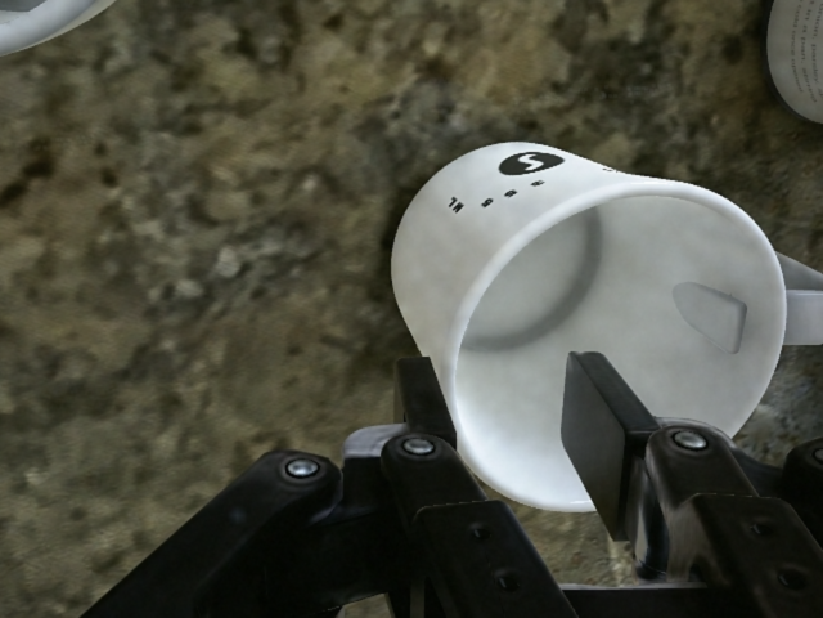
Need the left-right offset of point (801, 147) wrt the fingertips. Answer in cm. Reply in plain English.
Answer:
For point (801, 147): 13.8cm to the right.
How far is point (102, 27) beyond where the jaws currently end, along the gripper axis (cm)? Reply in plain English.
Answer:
About 9.8cm, forward only.
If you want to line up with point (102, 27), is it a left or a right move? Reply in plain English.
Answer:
Confirmed: left.
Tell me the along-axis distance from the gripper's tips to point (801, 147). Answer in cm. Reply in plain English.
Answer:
Approximately 14.4cm.
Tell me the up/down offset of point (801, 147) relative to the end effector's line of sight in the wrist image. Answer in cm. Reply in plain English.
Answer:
Shift 3.1cm up to line up.
